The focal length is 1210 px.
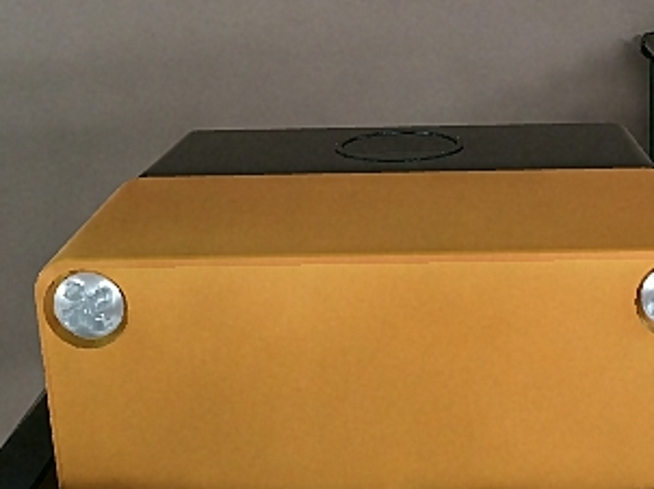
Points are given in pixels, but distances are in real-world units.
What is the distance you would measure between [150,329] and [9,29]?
0.377 m

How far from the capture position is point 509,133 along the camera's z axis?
17.4 centimetres

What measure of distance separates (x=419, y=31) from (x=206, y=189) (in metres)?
0.320

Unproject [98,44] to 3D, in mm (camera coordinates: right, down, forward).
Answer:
(-88, -78, 474)

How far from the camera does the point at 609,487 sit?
0.127 metres

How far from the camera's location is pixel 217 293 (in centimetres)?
12.4

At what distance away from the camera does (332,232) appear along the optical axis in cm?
12.9

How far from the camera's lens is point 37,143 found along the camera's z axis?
1.608 ft

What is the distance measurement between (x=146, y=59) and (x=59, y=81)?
0.036m

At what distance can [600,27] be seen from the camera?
0.444 metres

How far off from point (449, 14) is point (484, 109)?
0.039 meters

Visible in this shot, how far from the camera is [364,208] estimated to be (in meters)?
0.137

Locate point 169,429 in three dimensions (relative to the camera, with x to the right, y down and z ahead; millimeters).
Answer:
(-16, 19, 130)

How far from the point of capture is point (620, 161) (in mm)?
154

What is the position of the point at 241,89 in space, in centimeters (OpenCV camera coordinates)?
(-3.3, -6.0, 47.1)

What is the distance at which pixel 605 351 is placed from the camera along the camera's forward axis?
0.122m
